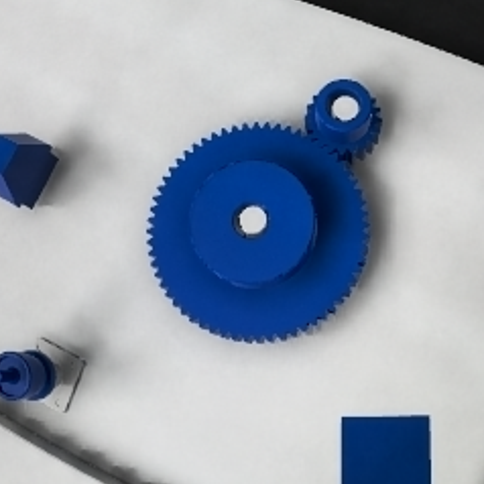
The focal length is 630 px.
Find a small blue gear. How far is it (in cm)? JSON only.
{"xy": [344, 133], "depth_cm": 17.0}
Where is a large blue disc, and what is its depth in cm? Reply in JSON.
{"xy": [230, 175], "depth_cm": 16.5}
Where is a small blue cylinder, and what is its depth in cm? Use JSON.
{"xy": [29, 369], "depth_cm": 14.5}
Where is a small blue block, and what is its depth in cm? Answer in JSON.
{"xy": [23, 159], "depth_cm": 16.6}
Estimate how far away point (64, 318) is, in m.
0.17
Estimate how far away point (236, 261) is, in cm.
15.9
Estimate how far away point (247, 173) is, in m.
0.17
